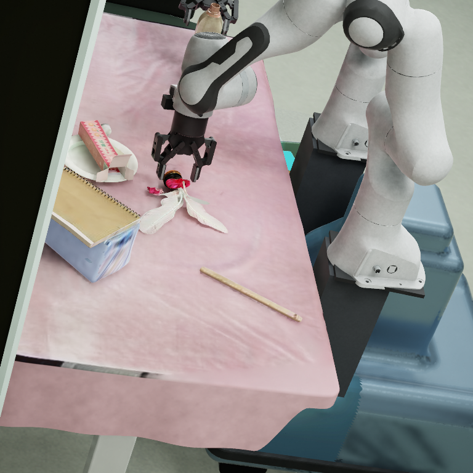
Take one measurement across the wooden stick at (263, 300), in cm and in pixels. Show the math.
Actual span ≈ 23.6 cm
Endpoints: (200, 268), (301, 320)
Span in the image = √((301 - 200)² + (320 - 268)²) = 114 px
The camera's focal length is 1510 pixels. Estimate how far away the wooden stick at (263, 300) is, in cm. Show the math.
Depth = focal length · actual span / span in the image = 1510 · 23.6 / 114 = 312.6 cm
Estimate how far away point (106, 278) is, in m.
3.016
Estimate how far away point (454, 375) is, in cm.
367.1
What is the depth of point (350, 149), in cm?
365.5
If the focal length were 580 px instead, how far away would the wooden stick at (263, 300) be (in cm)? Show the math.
Depth = focal length · actual span / span in the image = 580 · 23.6 / 114 = 120.1 cm
